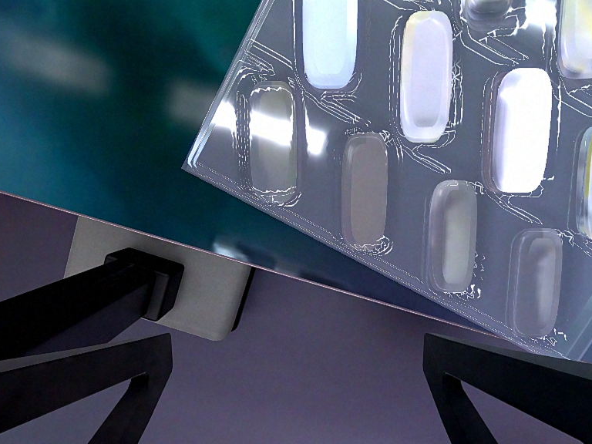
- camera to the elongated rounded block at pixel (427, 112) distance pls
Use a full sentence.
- The depth of the elongated rounded block at pixel (427, 112) is 15.8 cm.
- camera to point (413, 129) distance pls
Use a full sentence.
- The depth of point (413, 129) is 16.0 cm.
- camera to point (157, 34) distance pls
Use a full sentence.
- The depth of point (157, 34) is 18.3 cm.
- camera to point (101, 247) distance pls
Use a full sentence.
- The depth of point (101, 247) is 77.9 cm.
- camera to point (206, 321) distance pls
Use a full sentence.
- The depth of point (206, 321) is 78.7 cm.
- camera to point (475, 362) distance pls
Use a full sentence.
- The depth of point (475, 362) is 6.9 cm.
